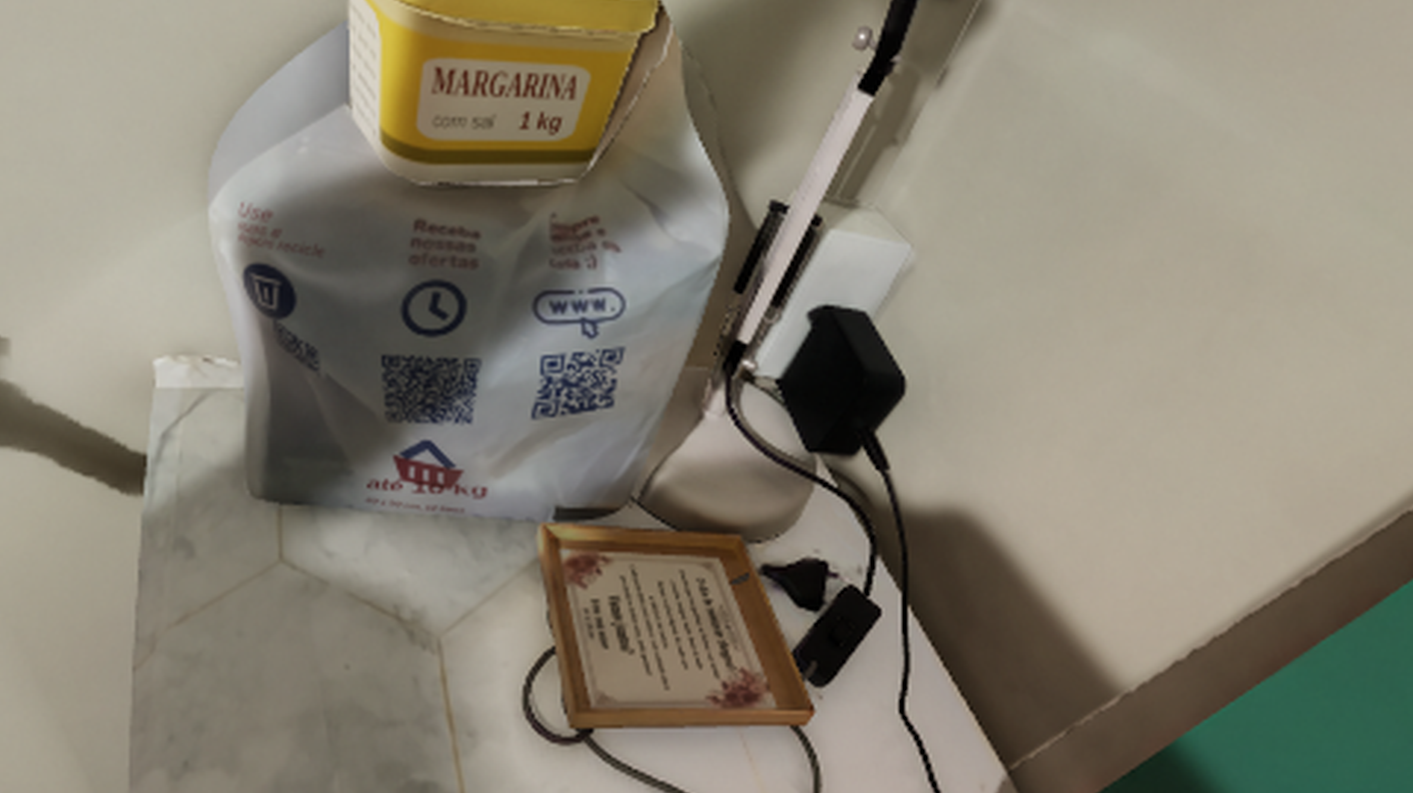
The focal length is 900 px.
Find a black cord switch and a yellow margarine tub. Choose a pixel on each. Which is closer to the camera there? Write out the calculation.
Black cord switch: pixel (826, 644), depth ≈ 52.5 cm
Yellow margarine tub: pixel (541, 113), depth ≈ 40.8 cm
Depths: 40.8 < 52.5
Closer to the camera: yellow margarine tub
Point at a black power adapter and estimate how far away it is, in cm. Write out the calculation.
Location: (856, 386)
Opposite edges: (826, 454), (855, 308)
Size in pixels = √((855 − 826)² + (454 − 308)²) = 149 px
True size ≈ 10.1 cm
Depth = focal length × true size / size in pixels = 900 × 10.1 / 149 = 61.0 cm
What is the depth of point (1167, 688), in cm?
42.9
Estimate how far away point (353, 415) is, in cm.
43.7
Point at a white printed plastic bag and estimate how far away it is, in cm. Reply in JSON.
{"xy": [339, 280], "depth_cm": 37.8}
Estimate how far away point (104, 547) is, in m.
0.648
